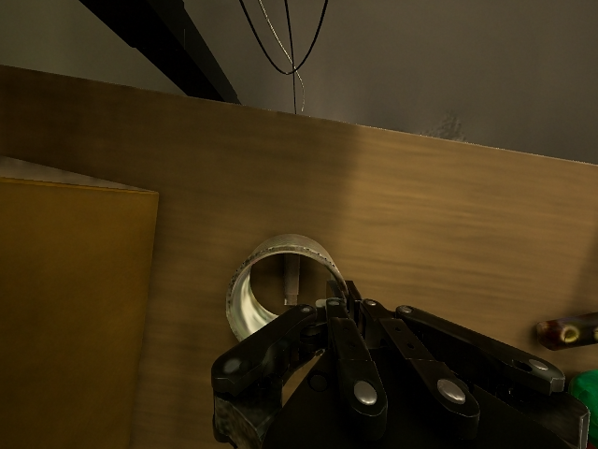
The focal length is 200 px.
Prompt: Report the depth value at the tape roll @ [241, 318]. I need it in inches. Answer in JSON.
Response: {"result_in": 5.8}

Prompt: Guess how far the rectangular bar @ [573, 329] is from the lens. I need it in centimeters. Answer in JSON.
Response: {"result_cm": 18.4}

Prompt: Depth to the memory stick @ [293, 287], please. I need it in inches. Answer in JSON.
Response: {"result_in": 7.5}

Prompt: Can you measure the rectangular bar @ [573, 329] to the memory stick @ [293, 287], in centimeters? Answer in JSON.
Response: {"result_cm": 26.4}

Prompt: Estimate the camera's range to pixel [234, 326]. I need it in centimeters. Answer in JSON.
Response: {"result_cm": 13.7}

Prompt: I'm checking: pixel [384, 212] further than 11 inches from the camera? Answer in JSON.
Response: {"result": false}

